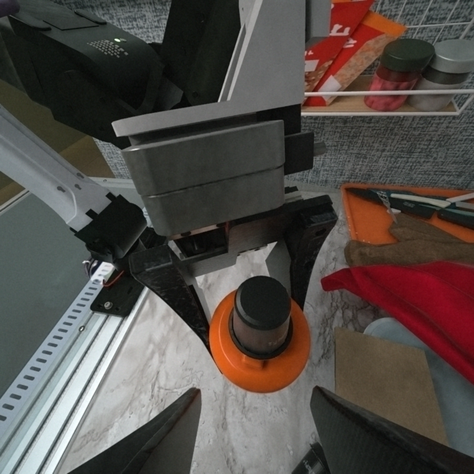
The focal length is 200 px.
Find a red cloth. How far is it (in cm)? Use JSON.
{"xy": [439, 284], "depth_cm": 25.6}
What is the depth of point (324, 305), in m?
0.336
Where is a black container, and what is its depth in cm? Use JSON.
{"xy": [261, 321], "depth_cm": 8.4}
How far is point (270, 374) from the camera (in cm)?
11.2
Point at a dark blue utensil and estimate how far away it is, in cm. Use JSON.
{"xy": [401, 192], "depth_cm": 49.2}
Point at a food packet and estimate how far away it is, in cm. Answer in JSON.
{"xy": [371, 38], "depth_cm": 30.0}
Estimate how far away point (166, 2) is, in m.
0.352
